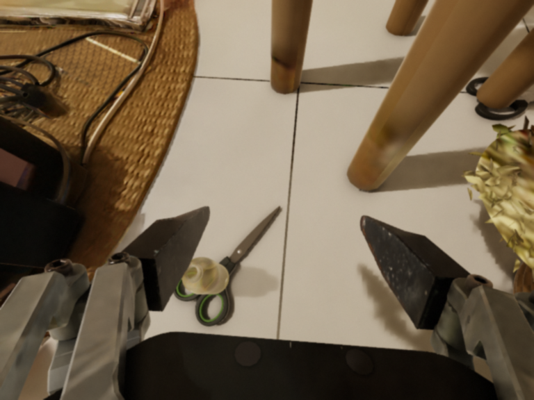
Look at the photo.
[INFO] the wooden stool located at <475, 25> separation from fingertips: 16.4 cm
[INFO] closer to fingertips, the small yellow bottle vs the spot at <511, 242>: the small yellow bottle
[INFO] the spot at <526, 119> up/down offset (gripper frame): up by 4.7 cm
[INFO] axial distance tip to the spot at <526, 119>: 11.1 cm
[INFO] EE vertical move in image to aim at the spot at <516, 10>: up
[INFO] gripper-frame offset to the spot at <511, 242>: right by 18.0 cm, then down by 4.3 cm, then forward by 4.6 cm
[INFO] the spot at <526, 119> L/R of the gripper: right
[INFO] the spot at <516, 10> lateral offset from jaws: right by 13.2 cm
